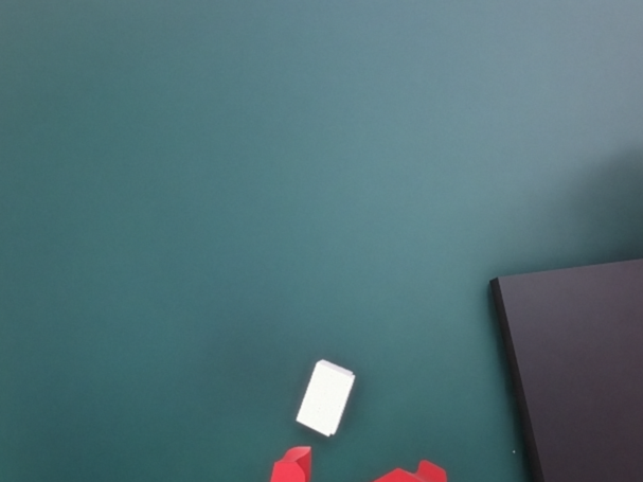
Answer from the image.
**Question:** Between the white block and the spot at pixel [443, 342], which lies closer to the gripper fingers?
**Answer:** The white block

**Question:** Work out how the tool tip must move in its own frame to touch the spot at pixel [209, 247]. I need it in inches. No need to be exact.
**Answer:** Left by 3 inches / up by 4 inches / forward by 3 inches

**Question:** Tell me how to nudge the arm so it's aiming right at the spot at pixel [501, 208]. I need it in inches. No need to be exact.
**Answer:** Right by 4 inches / up by 4 inches

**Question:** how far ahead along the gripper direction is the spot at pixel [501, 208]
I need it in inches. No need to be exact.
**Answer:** 2 inches

